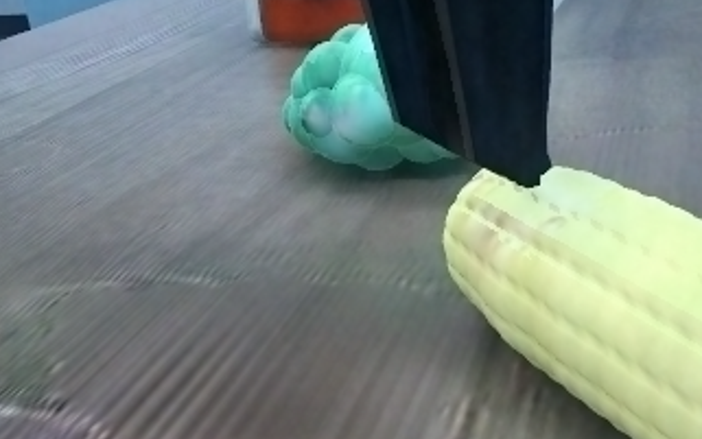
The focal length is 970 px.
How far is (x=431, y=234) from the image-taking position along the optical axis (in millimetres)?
233

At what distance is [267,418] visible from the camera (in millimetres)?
163

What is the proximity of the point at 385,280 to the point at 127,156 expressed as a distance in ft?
0.45

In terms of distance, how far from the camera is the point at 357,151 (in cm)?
26.8

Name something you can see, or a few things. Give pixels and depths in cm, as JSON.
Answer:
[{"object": "yellow toy corn", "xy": [574, 260], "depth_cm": 14.4}]

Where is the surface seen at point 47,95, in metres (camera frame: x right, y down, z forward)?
(-0.125, -0.051, 0.409)

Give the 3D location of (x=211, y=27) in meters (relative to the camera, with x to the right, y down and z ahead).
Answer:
(-0.074, -0.101, 0.524)

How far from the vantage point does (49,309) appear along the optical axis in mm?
212

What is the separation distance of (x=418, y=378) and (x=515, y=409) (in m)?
0.02

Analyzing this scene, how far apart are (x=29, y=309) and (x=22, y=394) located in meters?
0.04

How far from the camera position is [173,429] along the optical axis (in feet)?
0.53

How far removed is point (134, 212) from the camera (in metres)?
0.27

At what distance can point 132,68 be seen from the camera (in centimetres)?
44.3

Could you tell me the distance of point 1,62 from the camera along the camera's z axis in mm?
484
